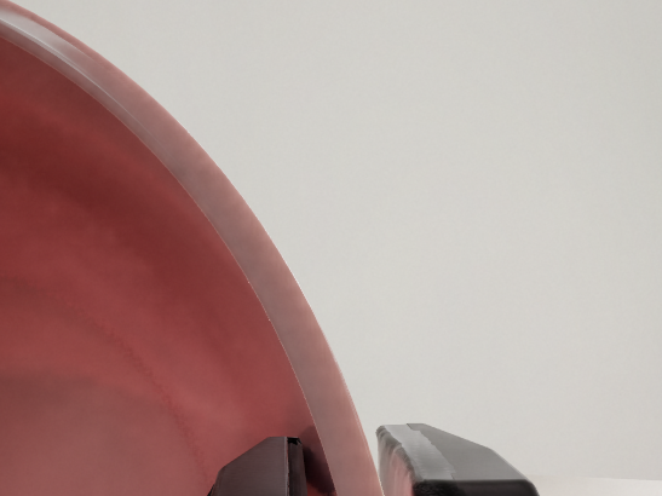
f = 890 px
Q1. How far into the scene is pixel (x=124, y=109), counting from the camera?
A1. 7.2 cm

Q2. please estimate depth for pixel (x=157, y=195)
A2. 9.8 cm

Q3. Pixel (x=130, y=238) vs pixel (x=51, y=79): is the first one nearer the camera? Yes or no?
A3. No

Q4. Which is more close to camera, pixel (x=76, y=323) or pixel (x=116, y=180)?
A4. Pixel (x=116, y=180)

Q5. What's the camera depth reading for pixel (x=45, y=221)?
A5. 11.8 cm

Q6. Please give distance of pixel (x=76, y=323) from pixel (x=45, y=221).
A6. 1.6 cm

